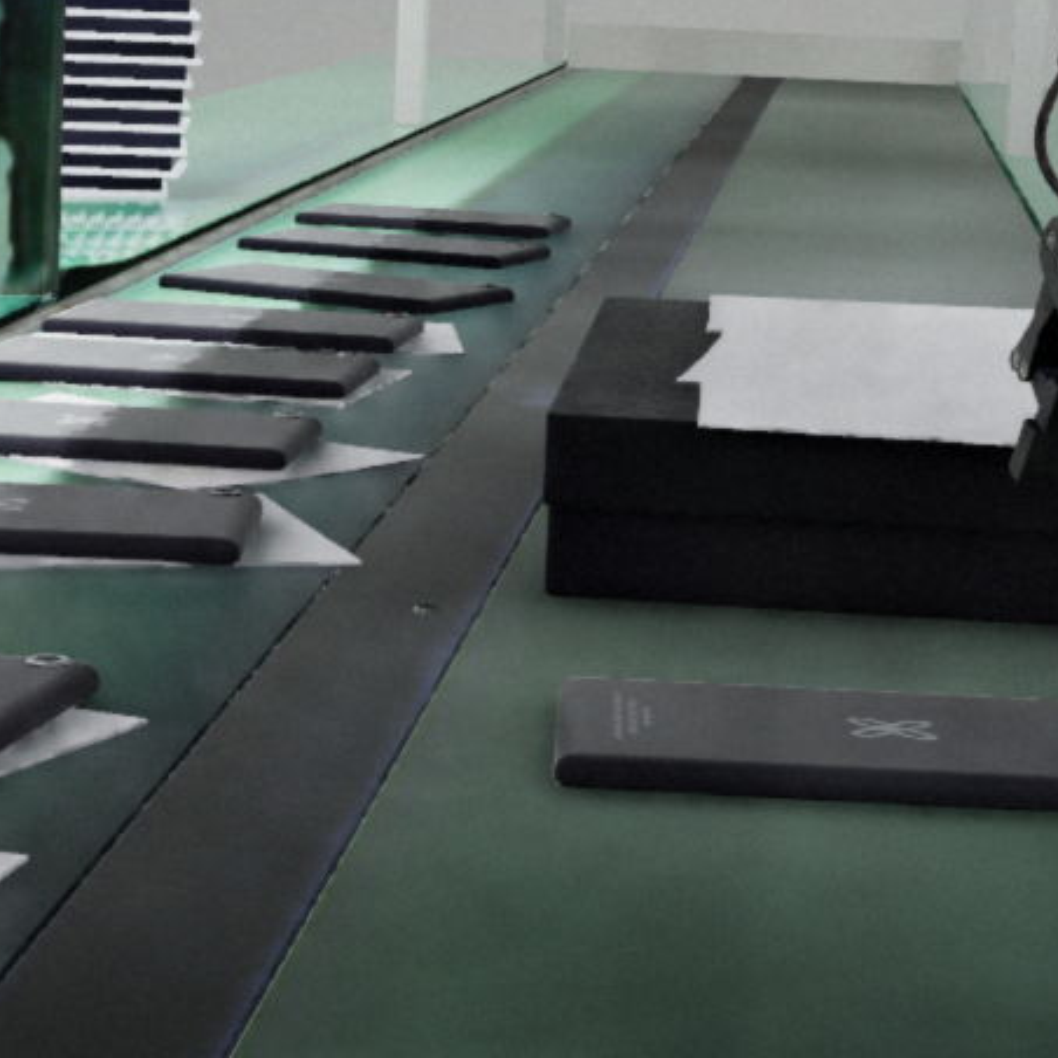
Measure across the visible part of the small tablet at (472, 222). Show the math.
Physical size ≈ 21.9 cm
Endpoints: (297, 213), (568, 227)
Size in pixels = √((568 - 297)² + (227 - 213)²) = 271 px
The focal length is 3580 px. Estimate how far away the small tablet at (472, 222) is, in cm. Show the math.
Distance = focal length · physical size / size in pixels = 3580 · 21.9 / 271 = 289.3 cm
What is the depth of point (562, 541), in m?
1.346
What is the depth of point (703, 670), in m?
1.232
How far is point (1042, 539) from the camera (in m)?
1.331
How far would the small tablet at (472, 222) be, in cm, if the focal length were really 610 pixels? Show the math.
Distance = focal length · physical size / size in pixels = 610 · 21.9 / 271 = 49.3 cm
